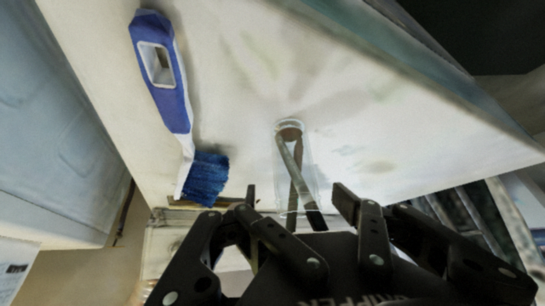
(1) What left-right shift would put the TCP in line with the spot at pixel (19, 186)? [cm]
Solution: left 32.8
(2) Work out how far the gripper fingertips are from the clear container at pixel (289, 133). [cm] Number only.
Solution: 5.9
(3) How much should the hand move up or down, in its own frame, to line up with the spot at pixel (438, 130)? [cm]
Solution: up 4.9
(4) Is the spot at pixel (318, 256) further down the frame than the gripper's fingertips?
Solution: yes
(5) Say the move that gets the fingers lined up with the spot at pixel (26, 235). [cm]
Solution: left 37.2, then down 10.2
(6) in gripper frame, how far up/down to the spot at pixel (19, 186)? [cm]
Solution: down 1.6
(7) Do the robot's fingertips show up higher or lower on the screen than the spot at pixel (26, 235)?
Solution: higher
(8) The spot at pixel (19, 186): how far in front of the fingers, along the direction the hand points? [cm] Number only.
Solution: 6.8
